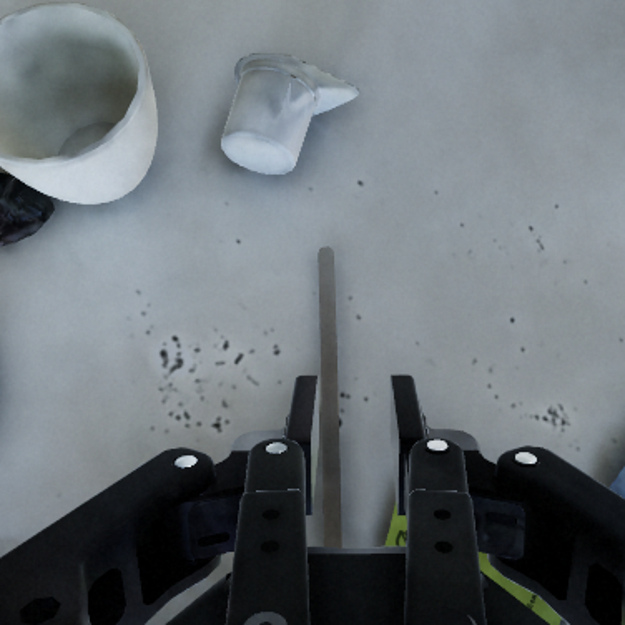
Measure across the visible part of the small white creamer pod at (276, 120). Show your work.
Real size ≈ 4.5 cm
Endpoints: (251, 171), (305, 62)
Apparent size = √((305 − 251)² + (171 − 62)²) = 122 px
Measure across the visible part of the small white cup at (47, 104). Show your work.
Real size ≈ 6.4 cm
Endpoints: (0, 166), (116, 16)
Apparent size = √((116 − 0)² + (166 − 16)²) = 190 px
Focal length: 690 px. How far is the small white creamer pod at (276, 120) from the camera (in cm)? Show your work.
Distance = focal length × real size / apparent size = 690 × 4.5 / 122 = 25.5 cm
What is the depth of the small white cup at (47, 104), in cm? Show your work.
Distance = focal length × real size / apparent size = 690 × 6.4 / 190 = 23.2 cm
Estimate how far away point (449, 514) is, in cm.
12.2
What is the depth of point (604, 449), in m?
0.24
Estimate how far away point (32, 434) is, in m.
0.24
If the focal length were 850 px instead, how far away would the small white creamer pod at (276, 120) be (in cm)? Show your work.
Distance = focal length × real size / apparent size = 850 × 4.5 / 122 = 31.4 cm
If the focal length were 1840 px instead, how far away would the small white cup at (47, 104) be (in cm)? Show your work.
Distance = focal length × real size / apparent size = 1840 × 6.4 / 190 = 62.0 cm
